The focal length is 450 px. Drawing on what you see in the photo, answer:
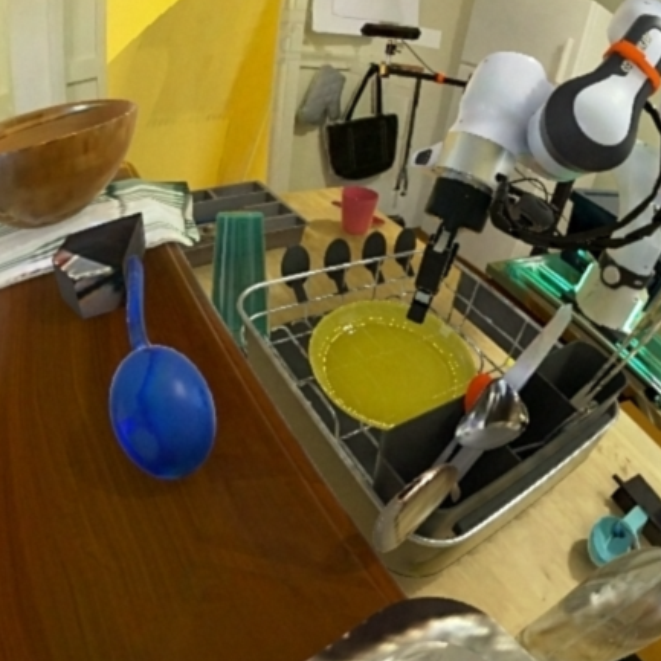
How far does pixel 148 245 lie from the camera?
0.49 metres

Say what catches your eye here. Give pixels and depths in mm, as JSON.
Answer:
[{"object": "metal utensil", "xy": [495, 411], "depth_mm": 328}, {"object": "blue ladle", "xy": [142, 405], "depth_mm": 242}, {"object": "wooden bowl", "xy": [66, 161], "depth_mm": 416}, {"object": "clear pump bottle", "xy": [641, 582], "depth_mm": 191}, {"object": "metal spoon", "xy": [393, 530], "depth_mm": 224}]

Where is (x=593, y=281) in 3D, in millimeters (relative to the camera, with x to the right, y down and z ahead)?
(557, -117, 839)

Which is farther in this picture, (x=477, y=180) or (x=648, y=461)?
(x=648, y=461)

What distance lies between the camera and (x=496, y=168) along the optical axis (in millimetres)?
450

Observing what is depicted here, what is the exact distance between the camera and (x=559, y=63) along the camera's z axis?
1625mm

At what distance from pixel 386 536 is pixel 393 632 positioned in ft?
0.26

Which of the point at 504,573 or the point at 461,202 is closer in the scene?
the point at 504,573

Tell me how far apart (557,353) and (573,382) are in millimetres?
73

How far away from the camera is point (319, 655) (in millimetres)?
135

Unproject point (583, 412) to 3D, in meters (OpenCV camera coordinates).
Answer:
(0.220, 0.068, 0.339)

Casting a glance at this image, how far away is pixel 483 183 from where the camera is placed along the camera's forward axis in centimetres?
46.5

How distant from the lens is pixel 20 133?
0.54 m

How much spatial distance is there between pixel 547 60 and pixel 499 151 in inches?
73.74

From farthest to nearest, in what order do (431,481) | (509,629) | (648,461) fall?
1. (648,461)
2. (509,629)
3. (431,481)

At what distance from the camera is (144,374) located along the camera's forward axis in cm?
25.0

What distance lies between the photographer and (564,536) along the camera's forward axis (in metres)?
0.41

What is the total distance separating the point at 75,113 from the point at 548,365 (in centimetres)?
75.5
